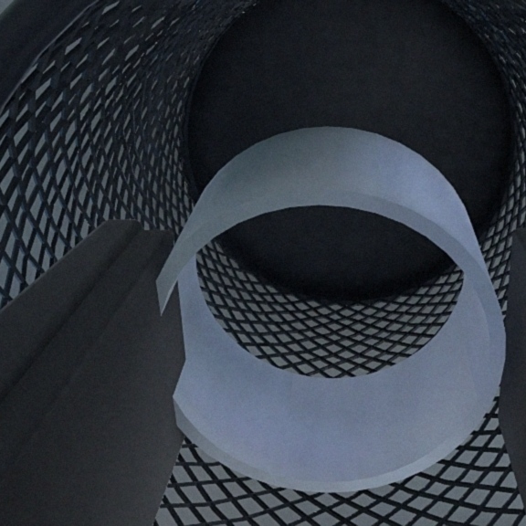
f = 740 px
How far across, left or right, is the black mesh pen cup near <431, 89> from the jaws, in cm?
I'd say 1.7 cm right.
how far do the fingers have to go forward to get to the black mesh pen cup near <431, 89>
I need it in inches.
Something like 3.7 in.
